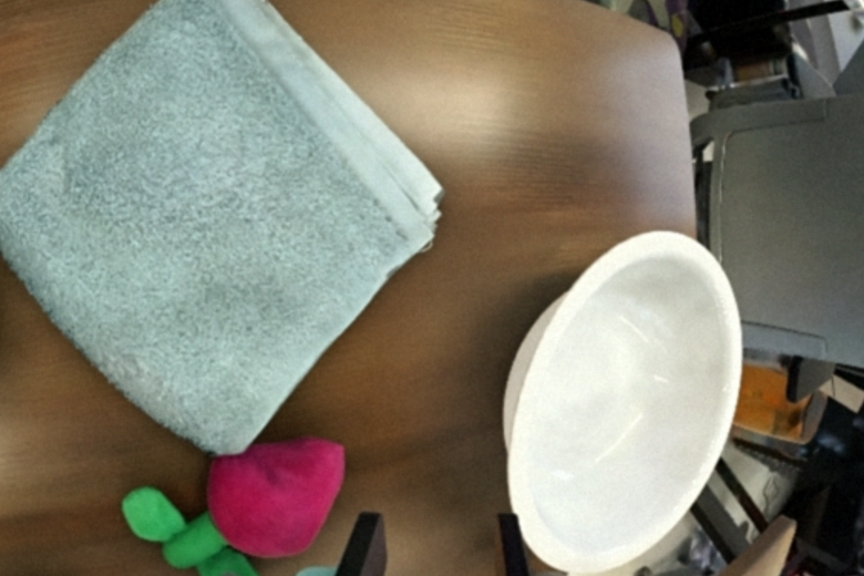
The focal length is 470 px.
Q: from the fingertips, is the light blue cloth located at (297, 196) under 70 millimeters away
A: No
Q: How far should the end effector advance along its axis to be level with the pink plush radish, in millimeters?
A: 41 millimeters
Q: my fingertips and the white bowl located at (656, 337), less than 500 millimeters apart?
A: Yes
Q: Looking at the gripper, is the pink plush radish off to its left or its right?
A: Left
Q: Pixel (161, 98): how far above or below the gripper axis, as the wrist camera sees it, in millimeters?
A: Up 155 millimeters
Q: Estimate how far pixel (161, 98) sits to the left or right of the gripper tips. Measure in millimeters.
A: Left 115 millimeters
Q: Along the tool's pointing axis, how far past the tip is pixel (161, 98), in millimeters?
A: 39 millimeters
